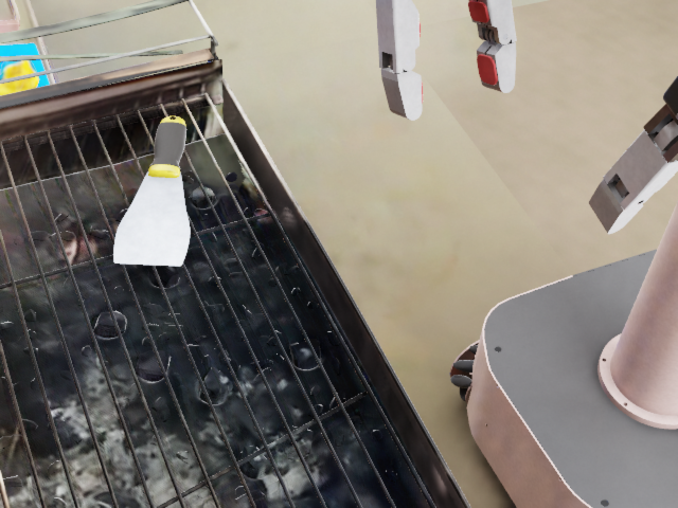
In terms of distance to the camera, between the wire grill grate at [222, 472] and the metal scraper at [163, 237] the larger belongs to the metal scraper.
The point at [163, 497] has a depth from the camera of 32.9 in.
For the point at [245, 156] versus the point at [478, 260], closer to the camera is the point at [245, 156].
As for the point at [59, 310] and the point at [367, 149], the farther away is the point at [367, 149].
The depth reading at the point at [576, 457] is 59.3 in.
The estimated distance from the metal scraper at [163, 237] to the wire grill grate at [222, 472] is 10.6 in.
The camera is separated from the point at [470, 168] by 91.3 in.
